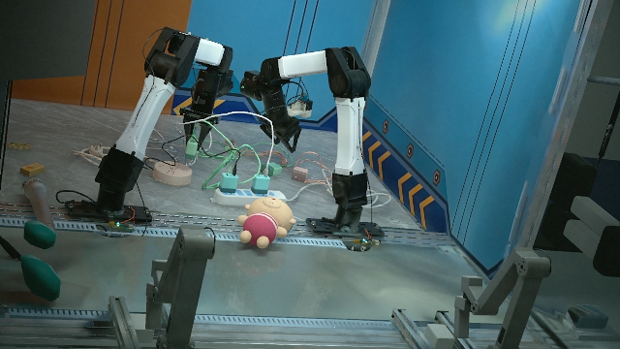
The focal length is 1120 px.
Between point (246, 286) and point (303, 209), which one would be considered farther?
point (303, 209)

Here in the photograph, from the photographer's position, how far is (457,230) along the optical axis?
297.5 cm

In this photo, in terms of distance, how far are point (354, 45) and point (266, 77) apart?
2.284ft

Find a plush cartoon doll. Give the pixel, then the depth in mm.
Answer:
[277, 217], 2708 mm

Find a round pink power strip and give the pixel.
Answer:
[172, 176]

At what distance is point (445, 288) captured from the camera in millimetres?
2706

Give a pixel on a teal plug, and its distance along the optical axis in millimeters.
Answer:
(263, 183), 2898 millimeters

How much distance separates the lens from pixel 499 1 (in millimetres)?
2879

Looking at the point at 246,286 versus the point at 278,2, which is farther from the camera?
the point at 278,2

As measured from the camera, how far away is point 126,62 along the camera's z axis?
3.355 meters

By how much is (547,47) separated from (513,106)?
184 millimetres

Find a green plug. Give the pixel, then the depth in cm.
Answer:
(191,155), 290.7 cm

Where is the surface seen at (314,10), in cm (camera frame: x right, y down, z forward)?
(1.3, -50.8, 347.3)

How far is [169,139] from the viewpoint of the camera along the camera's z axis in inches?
126.71

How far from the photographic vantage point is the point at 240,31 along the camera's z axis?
11.250 ft

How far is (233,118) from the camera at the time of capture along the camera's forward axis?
3538 millimetres

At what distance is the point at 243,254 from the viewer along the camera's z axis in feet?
8.635

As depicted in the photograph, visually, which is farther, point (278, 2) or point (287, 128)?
point (278, 2)

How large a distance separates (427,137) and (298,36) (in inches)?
22.93

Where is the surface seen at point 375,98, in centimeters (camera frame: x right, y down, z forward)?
(20.6, -24.0, 353.8)

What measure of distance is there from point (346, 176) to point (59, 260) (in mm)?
770
